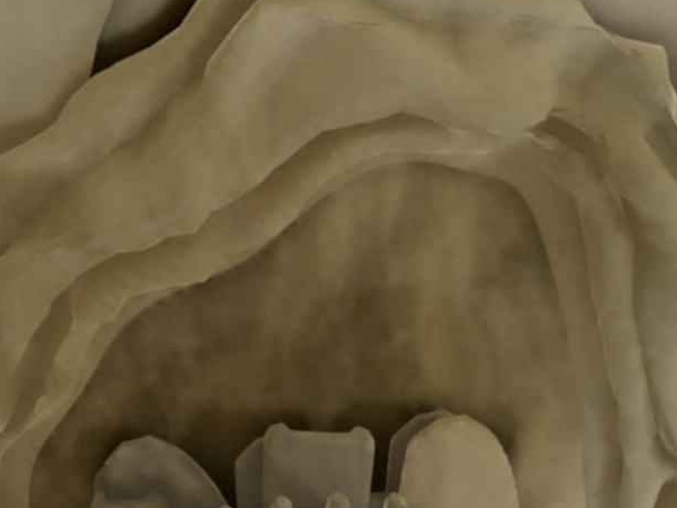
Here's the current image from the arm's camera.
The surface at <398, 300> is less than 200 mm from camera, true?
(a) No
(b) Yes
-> (b)
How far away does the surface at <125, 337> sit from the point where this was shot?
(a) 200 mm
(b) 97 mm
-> (b)
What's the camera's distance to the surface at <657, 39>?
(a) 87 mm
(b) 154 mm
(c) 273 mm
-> (a)
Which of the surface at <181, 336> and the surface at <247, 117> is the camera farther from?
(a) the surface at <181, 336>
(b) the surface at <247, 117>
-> (a)
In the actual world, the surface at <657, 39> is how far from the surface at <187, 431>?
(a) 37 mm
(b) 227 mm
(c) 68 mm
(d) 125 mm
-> (c)
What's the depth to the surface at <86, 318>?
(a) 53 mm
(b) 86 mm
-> (b)
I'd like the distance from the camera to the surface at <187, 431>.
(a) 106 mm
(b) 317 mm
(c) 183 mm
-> (a)
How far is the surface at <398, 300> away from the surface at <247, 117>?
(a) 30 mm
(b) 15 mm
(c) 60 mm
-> (a)
